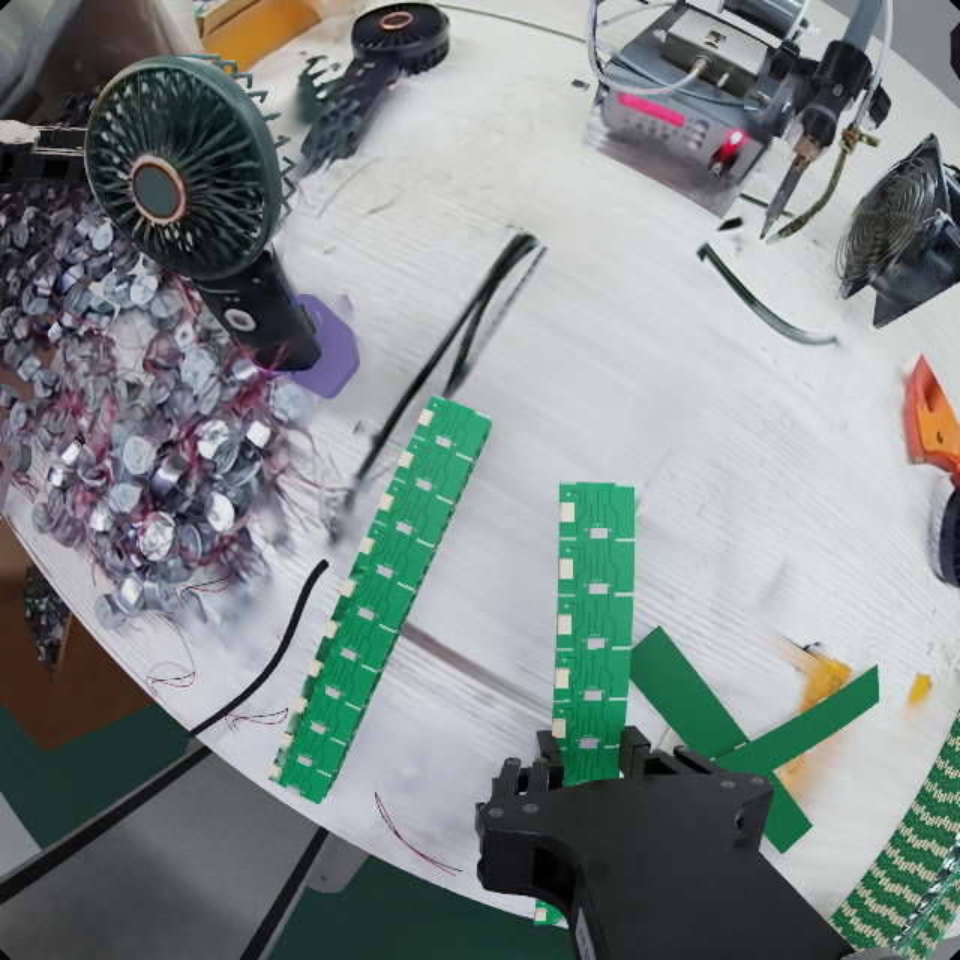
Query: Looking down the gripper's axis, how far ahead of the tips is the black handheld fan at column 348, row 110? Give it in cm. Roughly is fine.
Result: 3 cm
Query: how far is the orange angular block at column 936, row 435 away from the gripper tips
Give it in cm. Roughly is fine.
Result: 33 cm
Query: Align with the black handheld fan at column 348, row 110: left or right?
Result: left
